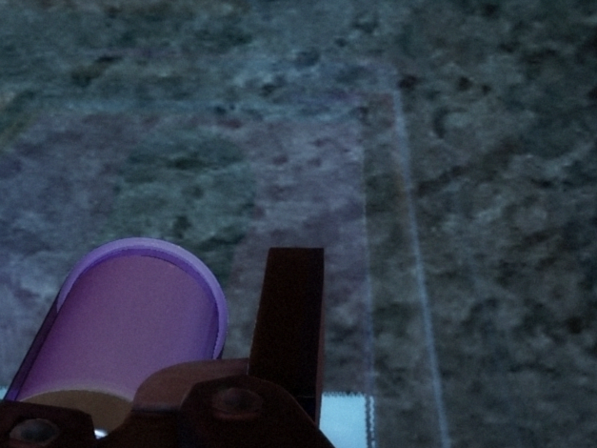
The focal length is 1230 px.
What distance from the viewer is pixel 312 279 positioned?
0.495ft

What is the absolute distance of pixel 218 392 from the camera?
12.1cm

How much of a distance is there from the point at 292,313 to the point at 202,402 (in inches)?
1.03

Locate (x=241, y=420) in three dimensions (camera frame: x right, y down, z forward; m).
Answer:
(-0.005, 0.018, 0.116)

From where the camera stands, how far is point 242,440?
0.11m

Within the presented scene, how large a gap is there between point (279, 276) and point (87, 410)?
0.302ft

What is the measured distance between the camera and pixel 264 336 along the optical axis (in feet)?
0.45

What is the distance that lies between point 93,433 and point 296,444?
1.9 cm

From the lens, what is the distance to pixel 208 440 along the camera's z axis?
0.11 m

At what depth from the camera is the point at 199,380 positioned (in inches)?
5.28

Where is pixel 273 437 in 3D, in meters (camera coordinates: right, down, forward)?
(-0.002, 0.019, 0.114)

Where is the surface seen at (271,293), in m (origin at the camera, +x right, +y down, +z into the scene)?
(-0.003, 0.008, 0.148)

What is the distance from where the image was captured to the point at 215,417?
117 millimetres

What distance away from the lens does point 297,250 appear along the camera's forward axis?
159 mm

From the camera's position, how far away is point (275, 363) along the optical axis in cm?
13.2

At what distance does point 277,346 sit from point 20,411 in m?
0.03
